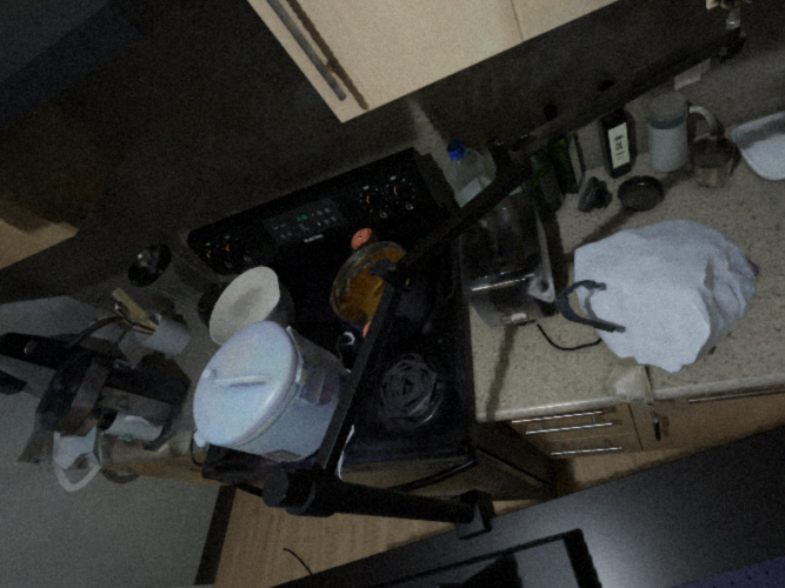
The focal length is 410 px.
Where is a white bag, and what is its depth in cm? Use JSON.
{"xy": [621, 275], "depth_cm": 75.2}
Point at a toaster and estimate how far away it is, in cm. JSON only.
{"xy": [499, 278], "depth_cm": 85.0}
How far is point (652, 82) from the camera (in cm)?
47.1
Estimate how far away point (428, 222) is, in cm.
115.5
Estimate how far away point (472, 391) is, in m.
0.913
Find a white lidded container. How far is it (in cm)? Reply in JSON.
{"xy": [267, 363], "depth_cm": 82.8}
